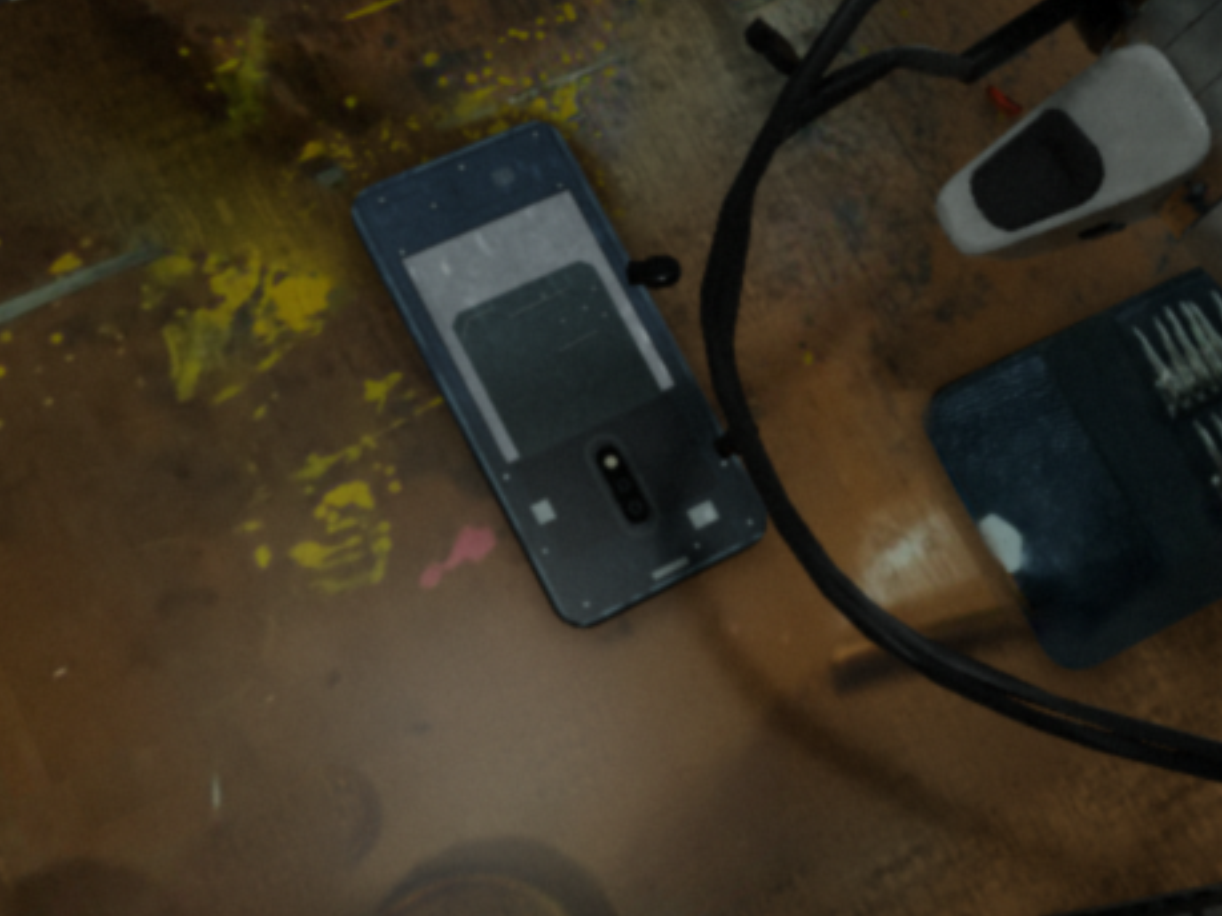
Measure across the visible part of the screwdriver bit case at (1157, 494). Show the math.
Real size ~ 11.1 cm
Edges: (1067, 327), (1215, 601)
Size in pixels = sqrt((1215 - 1067)**2 + (601 - 327)**2) = 311 px
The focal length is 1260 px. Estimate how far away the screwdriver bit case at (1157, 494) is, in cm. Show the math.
Distance from the camera = focal length * real size / size in pixels = 1260 * 11.1 / 311 = 45.0 cm
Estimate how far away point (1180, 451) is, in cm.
45.6
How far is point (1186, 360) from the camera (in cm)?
46.3
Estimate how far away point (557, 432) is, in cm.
42.3
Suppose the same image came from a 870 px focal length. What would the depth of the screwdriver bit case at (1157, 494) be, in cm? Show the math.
Distance from the camera = focal length * real size / size in pixels = 870 * 11.1 / 311 = 31.1 cm
